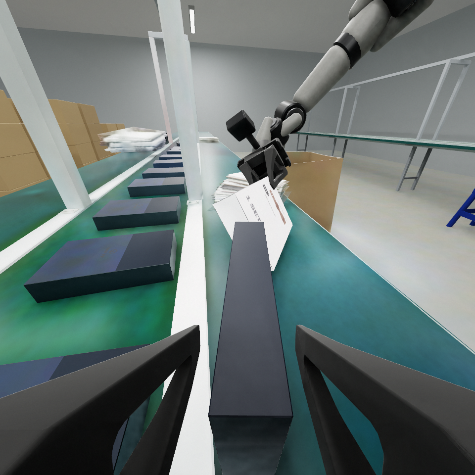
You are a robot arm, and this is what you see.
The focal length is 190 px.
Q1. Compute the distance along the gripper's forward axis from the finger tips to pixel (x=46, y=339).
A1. 10.4 centimetres

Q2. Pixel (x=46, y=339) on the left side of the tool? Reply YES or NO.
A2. YES

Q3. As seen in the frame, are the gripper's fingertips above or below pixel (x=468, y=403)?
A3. above

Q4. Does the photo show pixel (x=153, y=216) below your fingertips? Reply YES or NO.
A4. NO

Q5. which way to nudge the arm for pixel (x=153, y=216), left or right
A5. left

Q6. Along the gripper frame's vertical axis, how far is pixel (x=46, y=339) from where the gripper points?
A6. 7.5 centimetres down

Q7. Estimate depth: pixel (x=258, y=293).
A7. 12.8 centimetres

